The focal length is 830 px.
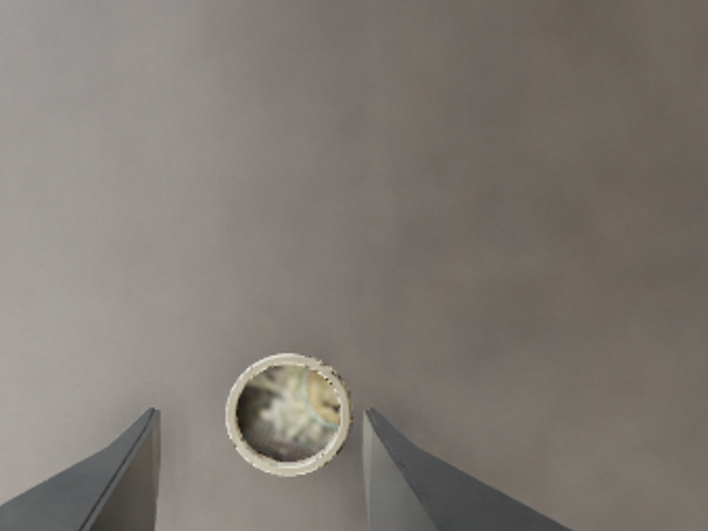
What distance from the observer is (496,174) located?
201 mm

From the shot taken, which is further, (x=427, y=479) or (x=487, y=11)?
(x=487, y=11)

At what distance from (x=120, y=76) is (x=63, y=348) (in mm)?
65

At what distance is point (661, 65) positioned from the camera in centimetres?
20.3

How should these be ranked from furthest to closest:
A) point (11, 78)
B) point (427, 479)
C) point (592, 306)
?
point (592, 306), point (11, 78), point (427, 479)

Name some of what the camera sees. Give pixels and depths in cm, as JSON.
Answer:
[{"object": "small ring", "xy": [264, 364], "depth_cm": 19.8}]

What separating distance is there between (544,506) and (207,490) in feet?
0.274

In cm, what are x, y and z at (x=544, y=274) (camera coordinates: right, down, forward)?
(4.4, 0.3, 20.5)

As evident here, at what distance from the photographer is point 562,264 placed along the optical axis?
0.205 metres

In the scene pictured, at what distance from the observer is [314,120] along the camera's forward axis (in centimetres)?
19.5

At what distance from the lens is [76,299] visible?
193mm

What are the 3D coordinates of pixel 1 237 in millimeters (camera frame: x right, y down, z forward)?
(-83, -7, 190)

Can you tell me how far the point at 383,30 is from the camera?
195mm

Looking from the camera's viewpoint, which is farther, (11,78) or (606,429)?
(606,429)

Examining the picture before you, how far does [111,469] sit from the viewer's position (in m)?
0.144

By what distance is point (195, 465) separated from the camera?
20.0 centimetres

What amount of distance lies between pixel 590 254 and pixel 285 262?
0.072 m

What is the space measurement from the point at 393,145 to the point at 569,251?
0.160 ft
